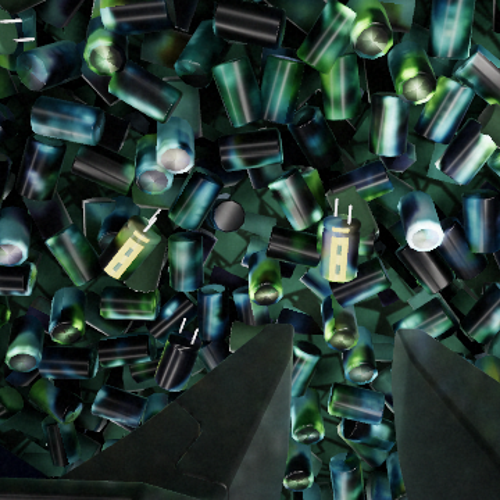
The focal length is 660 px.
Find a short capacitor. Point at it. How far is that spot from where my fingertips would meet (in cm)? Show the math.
Where the fingertips would meet: pixel (342, 356), depth ≈ 11.1 cm
Short capacitor: pixel (336, 265), depth ≈ 14.3 cm
Forward = object depth − fingertip depth = 14.3 − 11.1 = 3.2 cm
Right of the fingertips ≈ 0.0 cm
Down from the fingertips ≈ -1.4 cm
Straight-line distance = √(forward² + right² + down²) = √(3.2² + 0.0² + (-1.4)²) = 3.5 cm
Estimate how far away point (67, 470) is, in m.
0.189
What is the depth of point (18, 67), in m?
0.136
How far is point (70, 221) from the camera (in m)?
0.164
